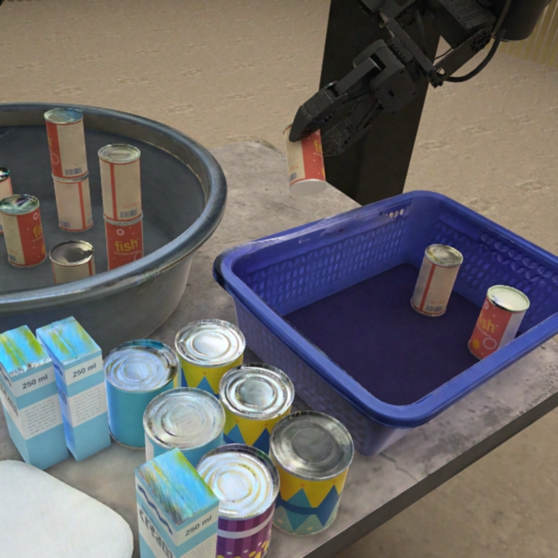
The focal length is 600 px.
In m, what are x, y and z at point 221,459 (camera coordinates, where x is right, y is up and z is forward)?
(-0.050, -0.155, 0.512)

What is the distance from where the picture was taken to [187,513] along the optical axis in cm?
41.1

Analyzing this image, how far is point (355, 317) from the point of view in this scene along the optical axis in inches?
32.10

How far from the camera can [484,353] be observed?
2.502ft

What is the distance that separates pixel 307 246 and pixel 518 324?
0.916ft

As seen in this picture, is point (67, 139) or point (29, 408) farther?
point (67, 139)

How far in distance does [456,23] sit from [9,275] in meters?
0.66

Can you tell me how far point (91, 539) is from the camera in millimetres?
510

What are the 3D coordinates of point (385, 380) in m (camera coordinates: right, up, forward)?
(0.129, -0.123, 0.722)

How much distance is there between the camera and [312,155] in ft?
2.57

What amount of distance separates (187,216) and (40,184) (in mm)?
281

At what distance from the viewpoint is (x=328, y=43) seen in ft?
3.81

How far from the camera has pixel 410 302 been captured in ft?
2.81

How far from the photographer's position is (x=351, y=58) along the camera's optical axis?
1.13m

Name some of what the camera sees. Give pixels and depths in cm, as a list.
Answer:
- carton (31, 417): 53.3 cm
- small can (302, 171): 77.8 cm

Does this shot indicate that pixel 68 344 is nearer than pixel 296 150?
Yes

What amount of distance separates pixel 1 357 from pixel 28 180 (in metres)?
0.52

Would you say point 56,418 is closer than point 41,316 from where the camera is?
Yes
